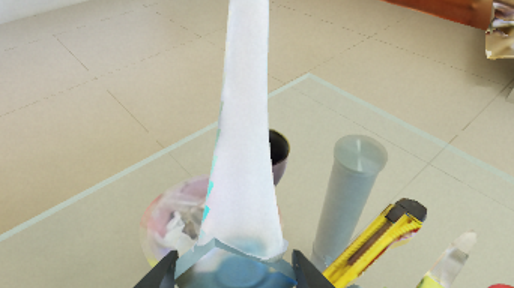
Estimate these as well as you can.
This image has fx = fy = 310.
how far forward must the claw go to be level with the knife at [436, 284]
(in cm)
14.5

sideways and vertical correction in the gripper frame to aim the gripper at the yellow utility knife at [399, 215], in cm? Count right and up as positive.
[16.2, -8.9]

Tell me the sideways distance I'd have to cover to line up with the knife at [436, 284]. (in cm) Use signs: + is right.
17.4

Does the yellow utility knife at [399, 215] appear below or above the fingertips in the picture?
above

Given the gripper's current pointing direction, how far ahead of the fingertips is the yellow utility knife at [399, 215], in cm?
19.8

